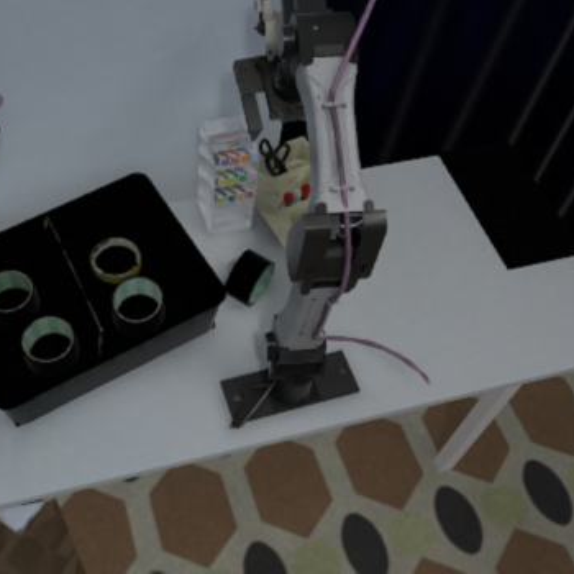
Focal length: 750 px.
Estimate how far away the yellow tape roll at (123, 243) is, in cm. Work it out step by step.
Actual span: about 8.5 cm
Edge pixels: (93, 269), (138, 249)
Apparent span = sqrt((138 - 93)^2 + (269 - 249)^2) = 49 px
Distance = focal length * actual span / apparent span = 750 * 8.5 / 49 = 130.1 cm
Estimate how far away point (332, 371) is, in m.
1.210
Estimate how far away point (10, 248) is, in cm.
129.1
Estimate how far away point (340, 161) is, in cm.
81.5
